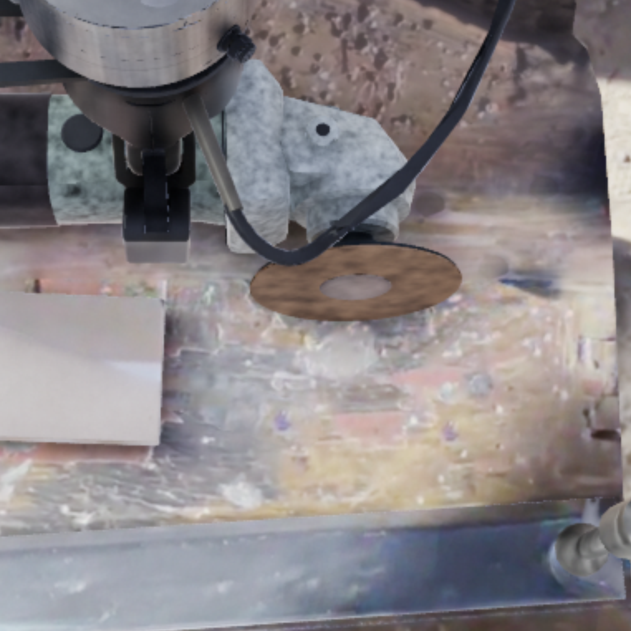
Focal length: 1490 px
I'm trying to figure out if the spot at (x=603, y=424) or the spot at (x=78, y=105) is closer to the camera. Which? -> the spot at (x=78, y=105)
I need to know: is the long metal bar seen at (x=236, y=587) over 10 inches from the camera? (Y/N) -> Y
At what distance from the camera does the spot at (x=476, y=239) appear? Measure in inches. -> ~29.7 inches
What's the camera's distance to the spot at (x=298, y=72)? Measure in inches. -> ~30.1 inches
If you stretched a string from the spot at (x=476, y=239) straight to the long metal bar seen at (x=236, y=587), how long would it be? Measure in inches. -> ~8.3 inches
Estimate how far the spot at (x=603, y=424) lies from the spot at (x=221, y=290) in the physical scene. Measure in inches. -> ~7.9 inches
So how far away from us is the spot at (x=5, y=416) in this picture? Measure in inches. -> ~27.6 inches
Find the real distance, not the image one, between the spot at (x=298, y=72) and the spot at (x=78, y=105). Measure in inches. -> ~8.1 inches
